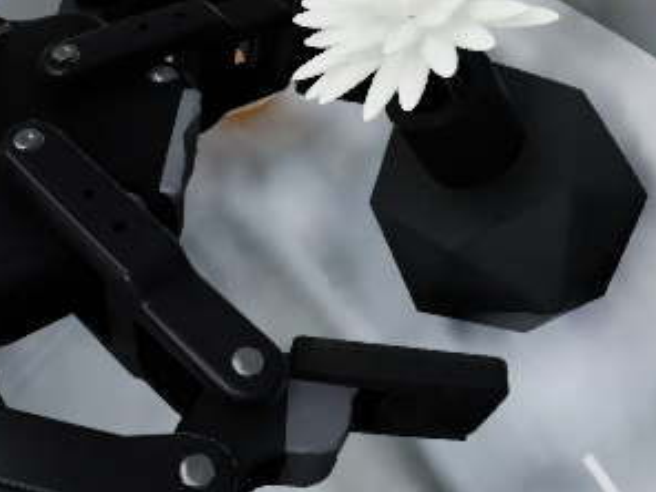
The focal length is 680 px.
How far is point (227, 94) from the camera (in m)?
0.162
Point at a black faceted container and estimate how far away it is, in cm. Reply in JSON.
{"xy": [530, 236], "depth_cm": 12.2}
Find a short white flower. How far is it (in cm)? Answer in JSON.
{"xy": [413, 29], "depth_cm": 7.7}
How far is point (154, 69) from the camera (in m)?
0.133
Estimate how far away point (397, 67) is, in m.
0.082
